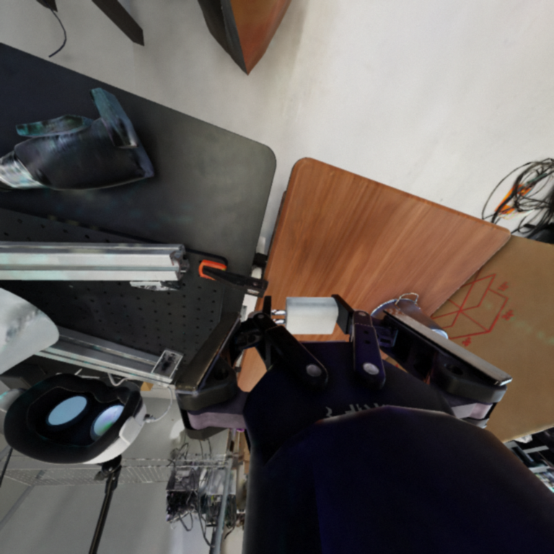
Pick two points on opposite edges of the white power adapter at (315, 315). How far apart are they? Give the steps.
True span: about 4.9 cm
Endpoints: (285, 315), (338, 315)
Apparent span = 338 - 285 = 53 px
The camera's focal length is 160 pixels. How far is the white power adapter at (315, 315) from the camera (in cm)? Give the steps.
Distance from the camera = focal length * true span / apparent span = 160 * 4.9 / 53 = 14.8 cm
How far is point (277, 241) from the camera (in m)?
0.232
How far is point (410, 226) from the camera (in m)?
0.228
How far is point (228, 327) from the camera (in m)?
0.099
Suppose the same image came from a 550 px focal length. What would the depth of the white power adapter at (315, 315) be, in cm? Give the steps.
Distance from the camera = focal length * true span / apparent span = 550 * 4.9 / 53 = 50.8 cm
